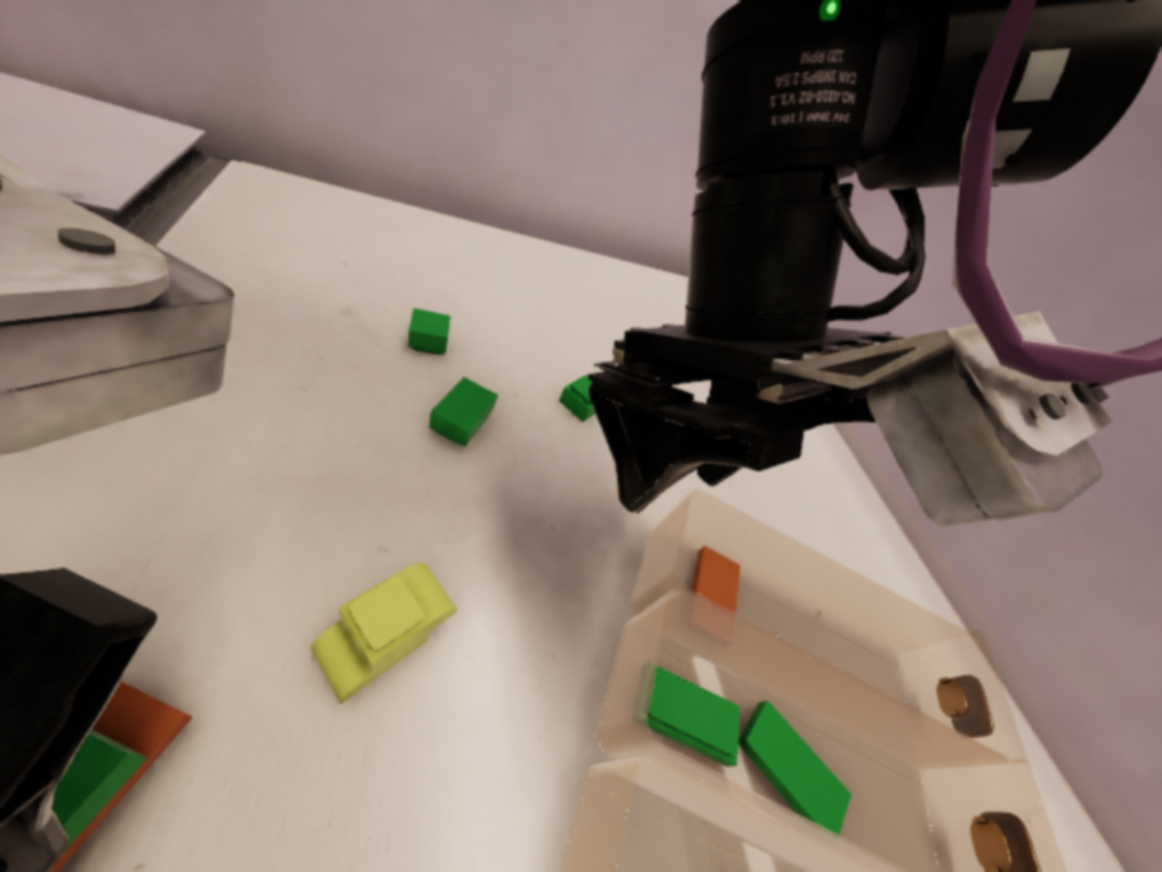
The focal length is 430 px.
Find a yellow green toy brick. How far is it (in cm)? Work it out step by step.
Location: (413, 588)
Edges: (376, 584), (414, 641)
Size in the image = √((414 - 376)² + (641 - 584)²) = 69 px
Real size ≈ 3.6 cm
Depth = focal length × real size / size in the image = 430 × 3.6 / 69 = 22.4 cm
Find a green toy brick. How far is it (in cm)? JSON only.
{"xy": [459, 417], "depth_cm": 32.1}
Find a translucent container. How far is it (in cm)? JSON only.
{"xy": [835, 600], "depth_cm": 33.1}
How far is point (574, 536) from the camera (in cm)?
31.8
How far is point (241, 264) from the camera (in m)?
0.375
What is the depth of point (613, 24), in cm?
46.3
